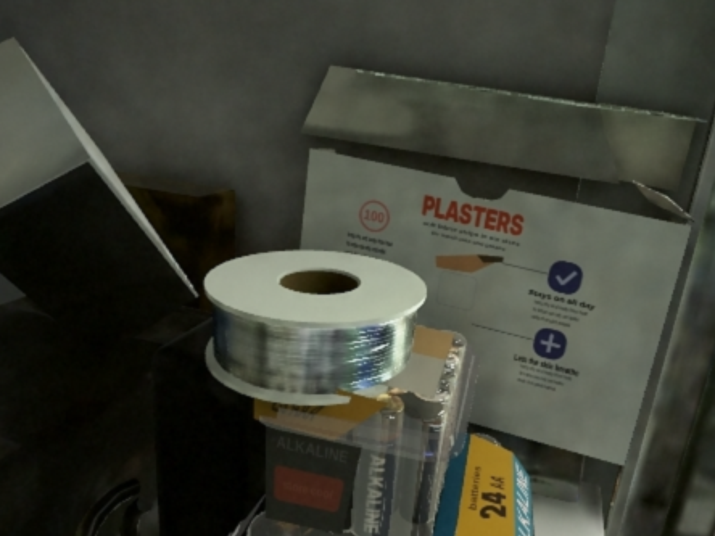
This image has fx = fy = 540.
Prompt: How far away from the viewer does the small battery pack at (334, 467) sit, in centimetres? Answer in a sentence.
Response: The small battery pack at (334, 467) has a depth from the camera of 13.9 cm.

Prompt: Next: depth of the spot at (649, 398) minus depth of the spot at (79, 322). [centimetres] Answer in a sentence.
Response: The distance from the camera to the spot at (649, 398) exceeds that to the spot at (79, 322) by 2.9 cm.

Prompt: Depth reading at the white spool at (359, 301), in centimetres? Answer in a sentence.
Response: Relative to the camera, the white spool at (359, 301) sits at a depth of 13.9 cm.

